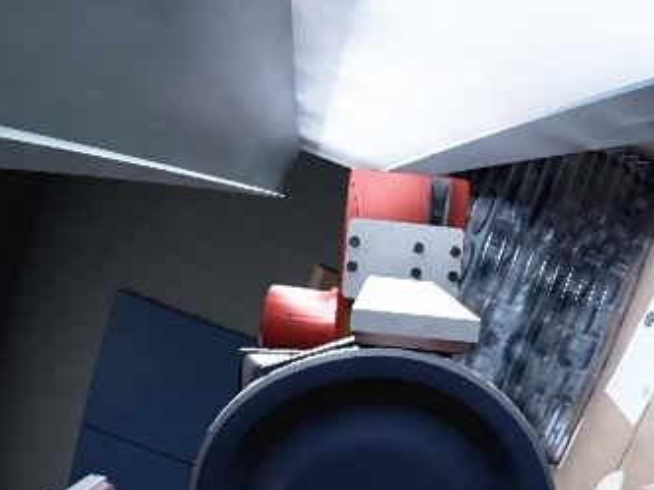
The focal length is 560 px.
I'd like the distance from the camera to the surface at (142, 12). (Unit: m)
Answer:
Roughly 0.091 meters
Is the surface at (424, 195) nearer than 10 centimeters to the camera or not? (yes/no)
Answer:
No
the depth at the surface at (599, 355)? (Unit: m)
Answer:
Roughly 0.699 meters
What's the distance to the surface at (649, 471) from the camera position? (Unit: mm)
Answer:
Roughly 521 millimeters
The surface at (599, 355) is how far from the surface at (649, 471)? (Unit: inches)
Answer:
Roughly 8.1 inches
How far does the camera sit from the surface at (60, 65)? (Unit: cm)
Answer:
Roughly 7.1 centimeters
